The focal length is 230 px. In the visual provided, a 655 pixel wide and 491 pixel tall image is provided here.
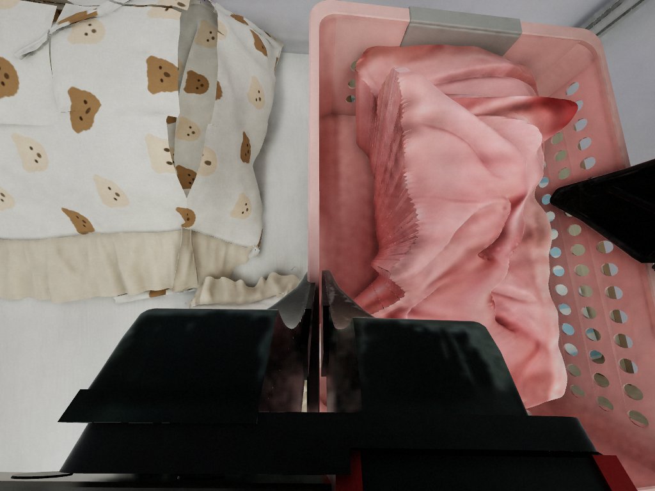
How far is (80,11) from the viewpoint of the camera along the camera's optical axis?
0.233 m

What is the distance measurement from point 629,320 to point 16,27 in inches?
21.73

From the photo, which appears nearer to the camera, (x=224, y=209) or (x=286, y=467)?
(x=286, y=467)

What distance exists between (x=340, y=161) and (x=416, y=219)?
14.5cm

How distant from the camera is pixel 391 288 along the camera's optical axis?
143 mm

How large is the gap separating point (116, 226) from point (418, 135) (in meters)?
0.355

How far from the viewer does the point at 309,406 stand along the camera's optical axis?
0.350ft

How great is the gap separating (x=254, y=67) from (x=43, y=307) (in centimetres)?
44.1

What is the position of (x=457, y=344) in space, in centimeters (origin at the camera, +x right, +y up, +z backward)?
(1.8, -1.4, -3.1)

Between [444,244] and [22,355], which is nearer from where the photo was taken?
[444,244]

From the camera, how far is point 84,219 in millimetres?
276

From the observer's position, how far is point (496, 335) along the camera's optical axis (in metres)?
0.145

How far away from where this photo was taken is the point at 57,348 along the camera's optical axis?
1.013ft

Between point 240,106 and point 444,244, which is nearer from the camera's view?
point 444,244

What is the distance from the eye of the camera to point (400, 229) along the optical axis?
0.388 feet

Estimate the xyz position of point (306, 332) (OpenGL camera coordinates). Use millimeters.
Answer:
(-8, -30, -79)

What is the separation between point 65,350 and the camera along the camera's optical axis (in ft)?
1.018
